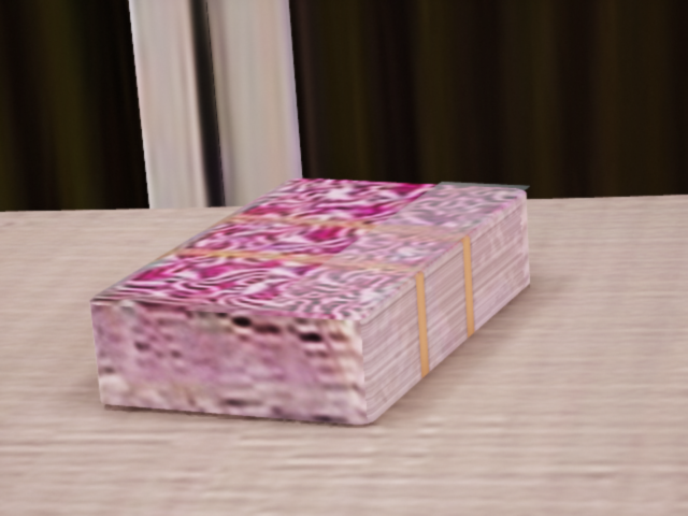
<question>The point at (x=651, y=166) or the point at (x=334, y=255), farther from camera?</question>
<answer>The point at (x=651, y=166)</answer>
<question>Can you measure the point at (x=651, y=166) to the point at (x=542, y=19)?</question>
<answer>0.070 m</answer>
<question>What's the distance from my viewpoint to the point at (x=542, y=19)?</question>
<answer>0.718 m</answer>
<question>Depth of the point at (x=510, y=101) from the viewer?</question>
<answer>0.726 m</answer>
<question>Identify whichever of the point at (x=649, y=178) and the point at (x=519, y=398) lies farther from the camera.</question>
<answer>The point at (x=649, y=178)</answer>
